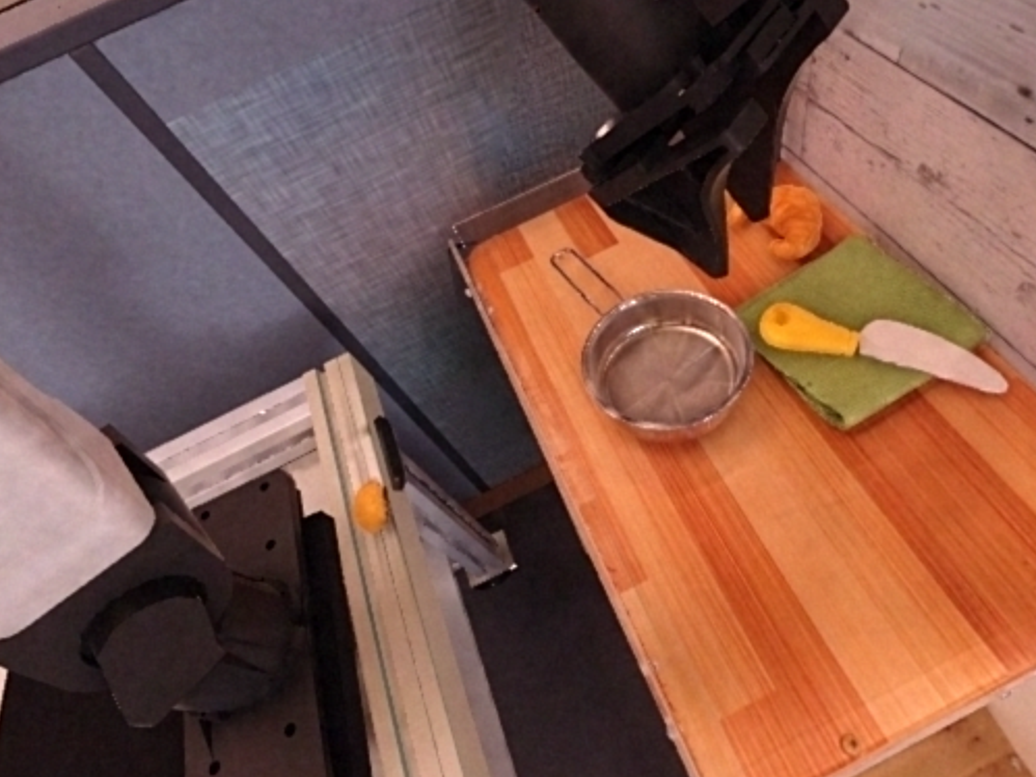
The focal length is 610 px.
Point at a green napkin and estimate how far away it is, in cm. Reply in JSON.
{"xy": [835, 277], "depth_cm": 38.4}
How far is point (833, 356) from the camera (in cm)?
35.4
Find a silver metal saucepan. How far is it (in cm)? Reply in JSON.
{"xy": [648, 358], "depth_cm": 39.1}
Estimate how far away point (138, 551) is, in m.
0.21
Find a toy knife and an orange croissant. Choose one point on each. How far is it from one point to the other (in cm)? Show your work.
Toy knife: pixel (883, 337), depth ≈ 34.5 cm
Orange croissant: pixel (800, 217), depth ≈ 39.9 cm
Offset in the image plane ≈ 8.5 cm
Depth offset = 39.9 - 34.5 = 5.4 cm
Total distance = sqrt(offset in the image plane^2 + depth offset^2) = sqrt(8.5^2 + 5.4^2) = 10.1 cm
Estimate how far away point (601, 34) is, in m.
0.24
